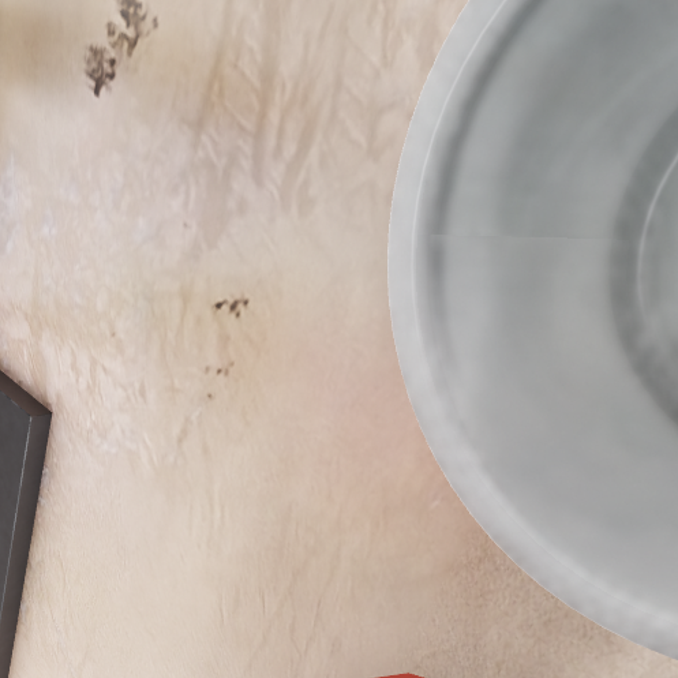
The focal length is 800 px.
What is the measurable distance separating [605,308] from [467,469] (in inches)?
2.37

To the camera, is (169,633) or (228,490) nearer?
(228,490)

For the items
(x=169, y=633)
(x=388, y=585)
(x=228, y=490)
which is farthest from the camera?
(x=169, y=633)

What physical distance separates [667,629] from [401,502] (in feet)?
0.360

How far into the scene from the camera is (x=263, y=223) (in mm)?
195

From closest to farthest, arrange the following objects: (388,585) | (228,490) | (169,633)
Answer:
1. (388,585)
2. (228,490)
3. (169,633)

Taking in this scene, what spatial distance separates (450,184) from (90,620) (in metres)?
0.225

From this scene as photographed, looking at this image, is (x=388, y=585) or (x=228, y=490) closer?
(x=388, y=585)

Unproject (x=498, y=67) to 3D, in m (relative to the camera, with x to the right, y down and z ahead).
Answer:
(0.016, -0.026, 0.081)

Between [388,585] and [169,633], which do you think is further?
[169,633]

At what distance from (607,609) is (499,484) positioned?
0.055ft

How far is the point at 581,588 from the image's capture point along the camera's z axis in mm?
75

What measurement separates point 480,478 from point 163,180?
15.5cm

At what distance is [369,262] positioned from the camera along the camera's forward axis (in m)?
0.177

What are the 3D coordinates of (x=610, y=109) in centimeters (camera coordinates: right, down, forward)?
(3.6, -3.0, 10.8)

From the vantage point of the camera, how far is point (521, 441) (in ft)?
0.298

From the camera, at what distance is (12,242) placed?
257 mm

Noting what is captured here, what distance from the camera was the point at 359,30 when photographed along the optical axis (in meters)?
0.174

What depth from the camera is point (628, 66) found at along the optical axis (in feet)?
0.331

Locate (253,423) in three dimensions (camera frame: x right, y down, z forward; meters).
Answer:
(-0.021, 0.022, 0.204)

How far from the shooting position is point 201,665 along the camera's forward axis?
22.7 cm

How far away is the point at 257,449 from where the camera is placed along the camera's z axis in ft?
0.669

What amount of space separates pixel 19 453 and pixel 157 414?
59mm
